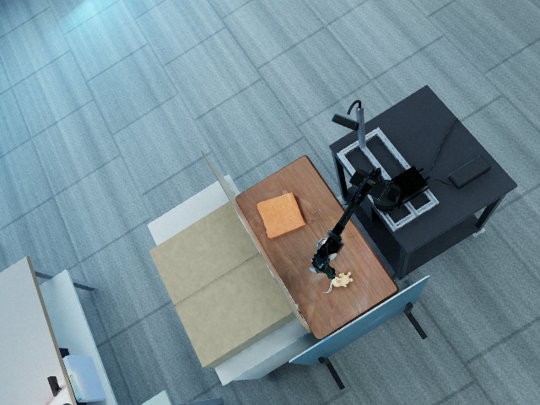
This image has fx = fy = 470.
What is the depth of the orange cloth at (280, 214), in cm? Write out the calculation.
Physical size ≈ 14.5 cm
Edge pixels: (263, 221), (298, 208)
Size in pixels = √((298 − 263)² + (221 − 208)²) = 37 px
Distance = focal length × physical size / size in pixels = 470 × 14.5 / 37 = 184.2 cm
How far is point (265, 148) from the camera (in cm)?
270.9
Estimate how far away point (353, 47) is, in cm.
280.7
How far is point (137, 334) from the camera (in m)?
2.500
